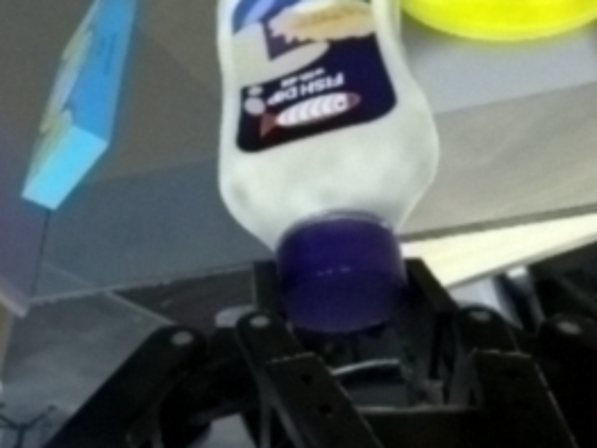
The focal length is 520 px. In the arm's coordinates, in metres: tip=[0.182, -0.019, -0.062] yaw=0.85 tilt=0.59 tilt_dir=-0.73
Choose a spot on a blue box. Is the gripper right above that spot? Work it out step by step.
Blue box: pixel (87, 83)
Spot straight below the gripper: (332, 269)
Error right in the picture ≈ -0.108 m
Error up in the picture ≈ -0.031 m, ignoring height (the point only appears above the landing spot because of the viewpoint)
Picture right, in the arm's axes = (cos(yaw), sin(yaw)) = (cos(0.85), sin(0.85)) = (0.660, 0.751)
Picture up, in the arm's axes = (-sin(yaw), cos(yaw)) = (-0.751, 0.660)
Move = error right * picture right + error up * picture up = -0.108 * (0.660, 0.751) + (-0.031) * (-0.751, 0.660) = (-0.048, -0.102) m
New position = tip + move = (0.182, -0.019) + (-0.048, -0.102) = (0.134, -0.121) m
Distance to move = sqrt((-0.048)^2 + (-0.102)^2) = 0.113 m
Lined up (within 0.02 m)? 0.113 >= 0.02, so no
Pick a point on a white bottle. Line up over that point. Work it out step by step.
White bottle: pixel (325, 85)
Spot straight below the gripper: (332, 269)
Error right in the picture ≈ -0.001 m
Error up in the picture ≈ 0.030 m
Picture right, in the arm's axes = (cos(yaw), sin(yaw)) = (cos(0.85), sin(0.85)) = (0.660, 0.751)
Picture up, in the arm's axes = (-sin(yaw), cos(yaw)) = (-0.751, 0.660)
Move = error right * picture right + error up * picture up = -0.001 * (0.660, 0.751) + 0.030 * (-0.751, 0.660) = (-0.023, 0.019) m
New position = tip + move = (0.182, -0.019) + (-0.023, 0.019) = (0.159, 0.000) m
Distance to move = sqrt((-0.023)^2 + 0.019^2) = 0.030 m
Lined up to begin with (within 0.02 m)? 0.030 >= 0.02, so no
